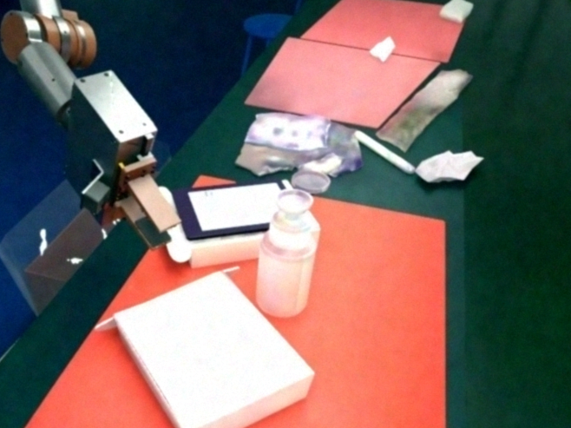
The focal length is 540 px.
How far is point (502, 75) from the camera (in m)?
1.227
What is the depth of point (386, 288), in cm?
65.3
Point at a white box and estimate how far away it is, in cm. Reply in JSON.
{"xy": [193, 372], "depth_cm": 50.4}
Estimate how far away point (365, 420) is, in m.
0.508
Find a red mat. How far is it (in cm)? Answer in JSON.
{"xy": [408, 37], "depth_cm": 142.0}
